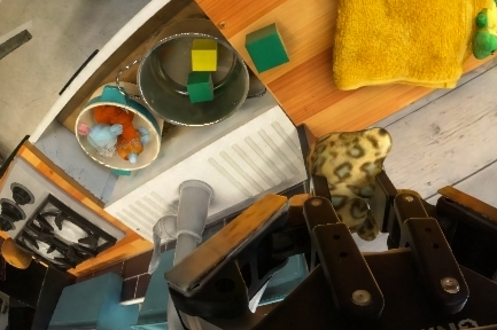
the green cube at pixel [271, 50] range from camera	245 mm
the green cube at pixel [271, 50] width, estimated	32 mm
